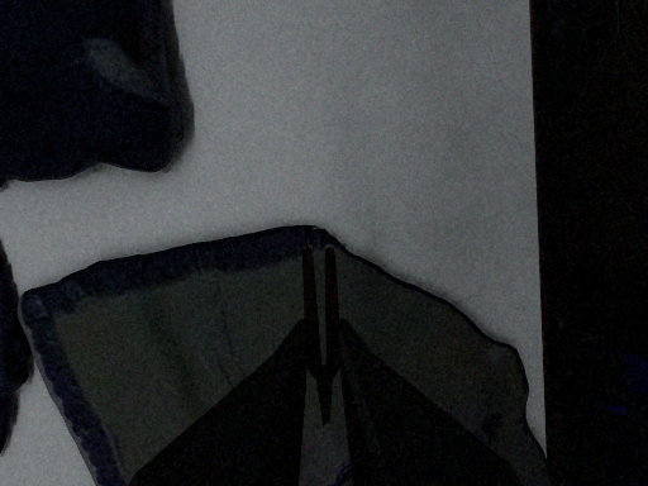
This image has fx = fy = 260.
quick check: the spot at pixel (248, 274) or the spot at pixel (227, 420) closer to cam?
Comparing the spot at pixel (248, 274) with the spot at pixel (227, 420), the nearer to the camera is the spot at pixel (227, 420).

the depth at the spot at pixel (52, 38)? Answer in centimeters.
Along the camera's viewing axis, the spot at pixel (52, 38) is 12.7 cm out.

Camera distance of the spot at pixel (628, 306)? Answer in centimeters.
Seen from the camera, the spot at pixel (628, 306) lies at a depth of 34.7 cm.

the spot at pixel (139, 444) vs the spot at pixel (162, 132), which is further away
Of the spot at pixel (139, 444) and the spot at pixel (162, 132), the more distant from the viewpoint is the spot at pixel (139, 444).

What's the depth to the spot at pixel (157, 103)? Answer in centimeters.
The camera sees the spot at pixel (157, 103) at a depth of 15.8 cm.

